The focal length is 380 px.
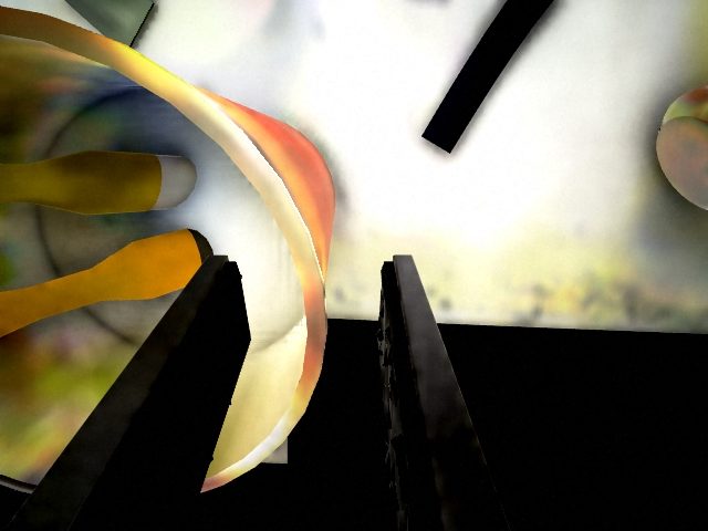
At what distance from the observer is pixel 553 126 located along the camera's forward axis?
19.3cm

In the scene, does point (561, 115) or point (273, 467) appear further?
point (273, 467)

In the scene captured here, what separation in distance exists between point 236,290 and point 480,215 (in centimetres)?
16.6

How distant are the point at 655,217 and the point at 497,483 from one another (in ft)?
0.709

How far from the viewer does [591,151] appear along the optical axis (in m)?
0.198

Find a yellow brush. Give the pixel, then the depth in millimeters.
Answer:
(49, 185), 94 millimeters

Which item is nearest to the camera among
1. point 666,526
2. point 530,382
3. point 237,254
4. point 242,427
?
point 242,427

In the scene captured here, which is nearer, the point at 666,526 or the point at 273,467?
the point at 273,467

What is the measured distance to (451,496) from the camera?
38 mm

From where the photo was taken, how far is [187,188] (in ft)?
0.403

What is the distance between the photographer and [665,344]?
241 mm

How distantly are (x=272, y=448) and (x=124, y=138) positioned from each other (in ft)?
0.337

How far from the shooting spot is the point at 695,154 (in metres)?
0.170

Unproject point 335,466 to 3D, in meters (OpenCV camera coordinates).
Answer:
(-0.014, 0.149, 0.281)

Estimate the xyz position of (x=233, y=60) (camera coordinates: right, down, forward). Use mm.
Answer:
(-58, -98, 182)

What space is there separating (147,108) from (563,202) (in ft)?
0.661

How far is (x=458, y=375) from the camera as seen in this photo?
0.250 meters

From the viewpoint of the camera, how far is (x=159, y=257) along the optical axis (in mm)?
120
